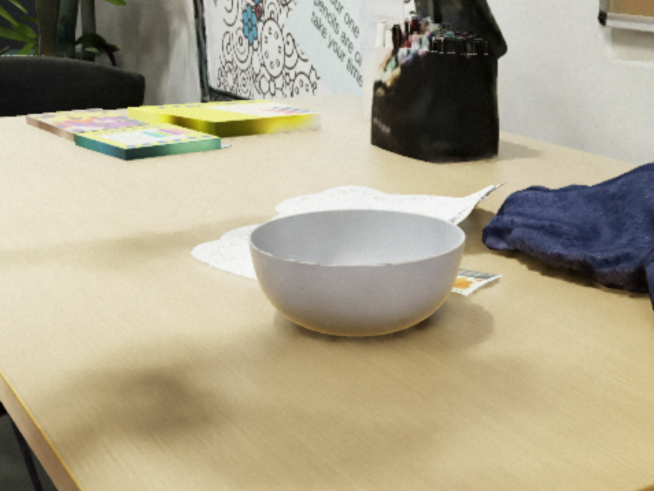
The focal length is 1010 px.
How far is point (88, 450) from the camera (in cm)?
59.6
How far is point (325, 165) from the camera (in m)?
1.38
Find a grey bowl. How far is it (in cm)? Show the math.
Position in the image: (325, 273)
Opposite edges: (255, 272), (459, 272)
Size in pixels = 459 - 255 = 204 px
True size: about 15.5 cm
Depth = focal length * true size / size in pixels = 1010 * 15.5 / 204 = 76.7 cm
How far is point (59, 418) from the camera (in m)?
0.64
